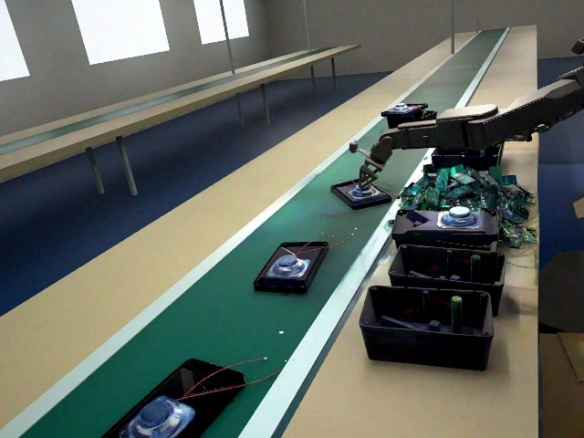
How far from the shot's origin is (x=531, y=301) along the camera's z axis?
100.5 cm

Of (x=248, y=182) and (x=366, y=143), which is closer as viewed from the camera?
(x=248, y=182)

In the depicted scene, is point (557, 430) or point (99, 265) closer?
point (557, 430)

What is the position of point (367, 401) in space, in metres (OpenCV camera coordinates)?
(0.130, 0.315, 0.812)

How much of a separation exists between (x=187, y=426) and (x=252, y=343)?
0.248 meters

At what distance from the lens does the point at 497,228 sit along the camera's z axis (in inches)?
43.43

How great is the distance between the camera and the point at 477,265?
40.75 inches

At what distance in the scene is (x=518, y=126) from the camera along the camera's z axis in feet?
4.335

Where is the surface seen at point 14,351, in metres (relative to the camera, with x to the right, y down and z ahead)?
(-0.645, 0.308, 1.090)

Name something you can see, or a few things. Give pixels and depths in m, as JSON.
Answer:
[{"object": "black open shell", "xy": [452, 327], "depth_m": 0.926}, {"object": "dark speaker housing", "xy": [371, 192], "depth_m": 1.634}]

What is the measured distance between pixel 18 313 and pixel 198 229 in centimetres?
58.8

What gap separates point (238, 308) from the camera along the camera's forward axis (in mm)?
1130

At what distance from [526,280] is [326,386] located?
0.551 metres

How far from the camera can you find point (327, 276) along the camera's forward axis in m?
1.216

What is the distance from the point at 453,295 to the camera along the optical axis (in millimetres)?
934

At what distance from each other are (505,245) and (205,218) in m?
0.996

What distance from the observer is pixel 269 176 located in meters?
2.064

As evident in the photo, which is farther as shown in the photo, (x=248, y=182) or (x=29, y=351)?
(x=248, y=182)
